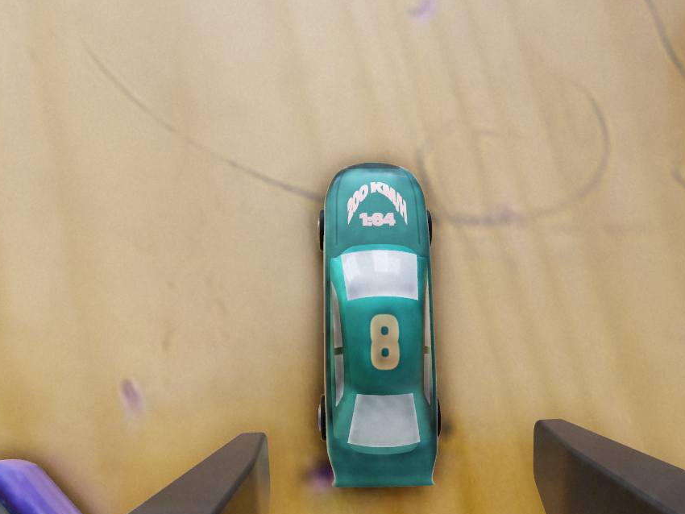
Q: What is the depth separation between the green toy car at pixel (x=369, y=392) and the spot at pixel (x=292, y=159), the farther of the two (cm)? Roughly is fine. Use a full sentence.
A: In this image, the spot at pixel (x=292, y=159) is behind the green toy car at pixel (x=369, y=392) by roughly 3 centimetres.
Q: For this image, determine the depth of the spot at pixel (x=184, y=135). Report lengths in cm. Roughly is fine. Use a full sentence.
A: From where the picture was taken, the spot at pixel (x=184, y=135) is about 16 centimetres away.
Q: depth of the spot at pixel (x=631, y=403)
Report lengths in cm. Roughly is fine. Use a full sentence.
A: The distance between the camera and the spot at pixel (x=631, y=403) comes out to 15 centimetres.
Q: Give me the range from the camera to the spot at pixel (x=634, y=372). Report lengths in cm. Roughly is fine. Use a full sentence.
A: The spot at pixel (x=634, y=372) lies at roughly 15 centimetres from the camera.
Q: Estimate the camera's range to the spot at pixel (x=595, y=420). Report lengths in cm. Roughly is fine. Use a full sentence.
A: The distance between the lens and the spot at pixel (x=595, y=420) is 15 centimetres.
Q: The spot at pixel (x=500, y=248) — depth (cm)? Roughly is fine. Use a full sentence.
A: From the lens, the spot at pixel (x=500, y=248) is about 16 centimetres away.
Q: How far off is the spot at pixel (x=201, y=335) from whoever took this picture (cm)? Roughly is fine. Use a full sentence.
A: The camera sees the spot at pixel (x=201, y=335) at a depth of 15 centimetres.
